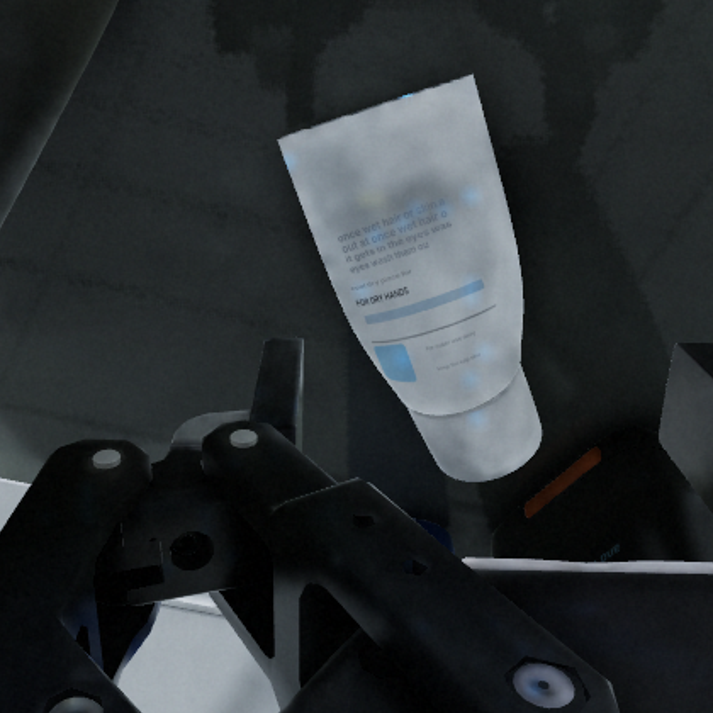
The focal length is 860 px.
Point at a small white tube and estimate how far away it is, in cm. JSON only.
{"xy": [398, 287], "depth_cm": 19.3}
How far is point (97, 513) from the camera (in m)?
0.10
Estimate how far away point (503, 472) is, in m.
0.20
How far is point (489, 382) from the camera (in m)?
0.19
